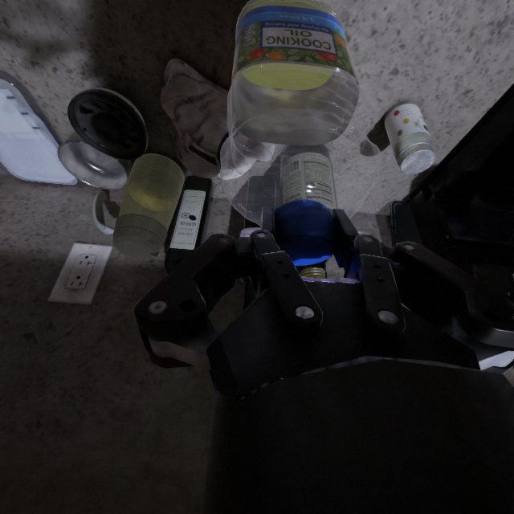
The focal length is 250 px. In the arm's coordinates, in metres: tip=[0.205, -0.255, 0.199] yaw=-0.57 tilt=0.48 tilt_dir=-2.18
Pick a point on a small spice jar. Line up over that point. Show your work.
Small spice jar: pixel (401, 116)
Spot straight below the gripper: (294, 60)
Offset right in the picture: about 0.160 m
Offset up in the picture: about -0.070 m
Picture right, in the arm's axes = (cos(yaw), sin(yaw)) = (cos(-0.57), sin(-0.57)) = (0.842, -0.540)
Picture up, in the arm's axes = (-sin(yaw), cos(yaw)) = (0.540, 0.842)
Move = offset right * picture right + offset up * picture up = 0.160 * (0.842, -0.540) + (-0.070) * (0.540, 0.842) = (0.097, -0.145) m
Target = tip + move = (0.205, -0.255) + (0.097, -0.145) = (0.302, -0.400) m
Length of the move = sqrt(0.097^2 + (-0.145)^2) = 0.174 m
Lined up already (within 0.02 m)? 0.174 >= 0.02, so no
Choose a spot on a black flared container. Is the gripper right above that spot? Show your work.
Black flared container: pixel (103, 108)
Spot straight below the gripper: (294, 60)
Offset right in the picture: about -0.246 m
Offset up in the picture: about -0.068 m
Picture right, in the arm's axes = (cos(yaw), sin(yaw)) = (cos(-0.57), sin(-0.57)) = (0.842, -0.540)
Picture up, in the arm's axes = (-sin(yaw), cos(yaw)) = (0.540, 0.842)
Move = offset right * picture right + offset up * picture up = -0.246 * (0.842, -0.540) + (-0.068) * (0.540, 0.842) = (-0.244, 0.076) m
Target = tip + move = (0.205, -0.255) + (-0.244, 0.076) = (-0.039, -0.179) m
Length of the move = sqrt((-0.244)^2 + 0.076^2) = 0.256 m
Lined up (within 0.02 m)? 0.256 >= 0.02, so no
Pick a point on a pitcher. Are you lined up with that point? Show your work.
Pitcher: pixel (140, 224)
Spot straight below the gripper: (294, 60)
Offset right in the picture: about -0.215 m
Offset up in the picture: about -0.190 m
Picture right, in the arm's axes = (cos(yaw), sin(yaw)) = (cos(-0.57), sin(-0.57)) = (0.842, -0.540)
Picture up, in the arm's axes = (-sin(yaw), cos(yaw)) = (0.540, 0.842)
Move = offset right * picture right + offset up * picture up = -0.215 * (0.842, -0.540) + (-0.190) * (0.540, 0.842) = (-0.284, -0.044) m
Target = tip + move = (0.205, -0.255) + (-0.284, -0.044) = (-0.079, -0.299) m
Length of the move = sqrt((-0.284)^2 + (-0.044)^2) = 0.287 m
Lined up (within 0.02 m)? 0.287 >= 0.02, so no
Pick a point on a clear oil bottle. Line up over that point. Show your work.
Clear oil bottle: pixel (282, 120)
Spot straight below the gripper: (294, 60)
Offset right in the picture: about -0.017 m
Offset up in the picture: about 0.039 m (as if seen from straight overhead; perspective puts the point's pixel below the landing spot)
Picture right, in the arm's axes = (cos(yaw), sin(yaw)) = (cos(-0.57), sin(-0.57)) = (0.842, -0.540)
Picture up, in the arm's axes = (-sin(yaw), cos(yaw)) = (0.540, 0.842)
Move = offset right * picture right + offset up * picture up = -0.017 * (0.842, -0.540) + 0.039 * (0.540, 0.842) = (0.007, 0.042) m
Target = tip + move = (0.205, -0.255) + (0.007, 0.042) = (0.212, -0.213) m
Length of the move = sqrt(0.007^2 + 0.042^2) = 0.043 m
Lined up already (within 0.02 m)? 0.043 >= 0.02, so no
